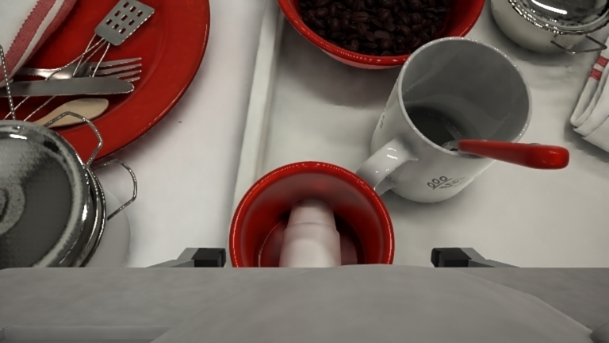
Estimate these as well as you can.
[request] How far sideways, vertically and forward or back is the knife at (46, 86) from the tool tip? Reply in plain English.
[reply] The arm brings its fingertips to the knife at (46, 86) by translating the gripper 0.205 m left, 0.074 m up and 0.193 m forward.
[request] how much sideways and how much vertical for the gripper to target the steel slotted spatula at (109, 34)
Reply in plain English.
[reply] The end effector points straight at the steel slotted spatula at (109, 34) after shifting 0.170 m left and 0.116 m up.
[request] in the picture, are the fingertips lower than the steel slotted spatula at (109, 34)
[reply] Yes.
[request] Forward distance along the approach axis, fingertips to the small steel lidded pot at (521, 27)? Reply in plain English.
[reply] The fingertips would draw level with the small steel lidded pot at (521, 27) after a forward move of 0.227 m.
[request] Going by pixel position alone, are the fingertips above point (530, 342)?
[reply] Yes.
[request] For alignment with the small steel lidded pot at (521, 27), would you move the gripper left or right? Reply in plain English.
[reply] With respect to the fingers, the small steel lidded pot at (521, 27) is located on the right.
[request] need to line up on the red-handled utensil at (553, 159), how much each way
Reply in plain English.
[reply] Before approaching the red-handled utensil at (553, 159), the arm must first move 0.090 m right and 0.040 m up.
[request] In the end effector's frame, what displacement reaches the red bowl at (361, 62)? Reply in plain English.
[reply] The three-part move needed to put the fingertips on the red bowl at (361, 62) is 0.030 m right, 0.089 m up and 0.167 m forward.
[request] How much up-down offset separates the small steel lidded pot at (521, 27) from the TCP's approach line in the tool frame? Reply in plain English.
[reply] In the gripper frame, the vertical correction needed to align with the small steel lidded pot at (521, 27) is 0.122 m up.
